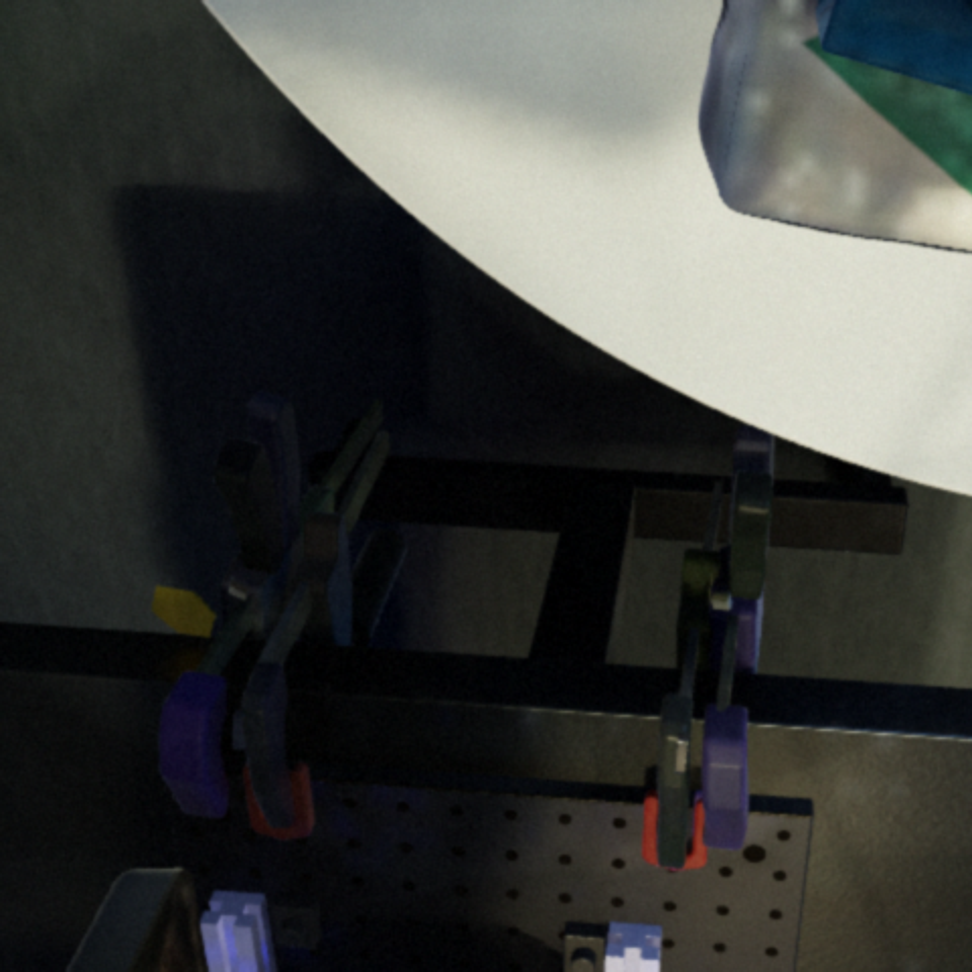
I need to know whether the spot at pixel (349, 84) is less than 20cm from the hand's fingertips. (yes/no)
No

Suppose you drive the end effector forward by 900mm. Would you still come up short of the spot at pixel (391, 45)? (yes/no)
No

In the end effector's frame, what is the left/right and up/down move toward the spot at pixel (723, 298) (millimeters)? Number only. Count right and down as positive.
(34, 55)

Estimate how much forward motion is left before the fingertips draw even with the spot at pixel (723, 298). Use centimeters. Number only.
39.8

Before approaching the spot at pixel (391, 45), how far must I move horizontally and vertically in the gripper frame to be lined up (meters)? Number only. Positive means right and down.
(-0.090, -0.041)

